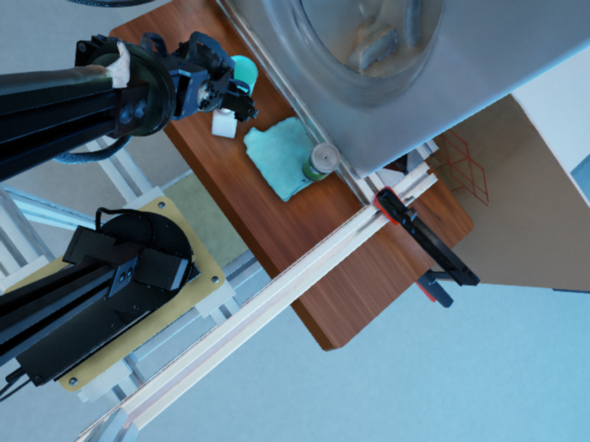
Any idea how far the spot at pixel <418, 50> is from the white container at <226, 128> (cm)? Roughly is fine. 28
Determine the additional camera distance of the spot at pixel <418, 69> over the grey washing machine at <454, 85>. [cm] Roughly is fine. 5
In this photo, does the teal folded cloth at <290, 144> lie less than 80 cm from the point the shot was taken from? Yes
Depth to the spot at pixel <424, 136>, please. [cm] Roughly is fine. 33
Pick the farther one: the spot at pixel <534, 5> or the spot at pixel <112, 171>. spot at pixel <112, 171>
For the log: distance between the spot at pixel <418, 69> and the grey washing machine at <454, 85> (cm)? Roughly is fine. 7
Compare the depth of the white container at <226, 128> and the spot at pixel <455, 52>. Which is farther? white container at <226, 128>
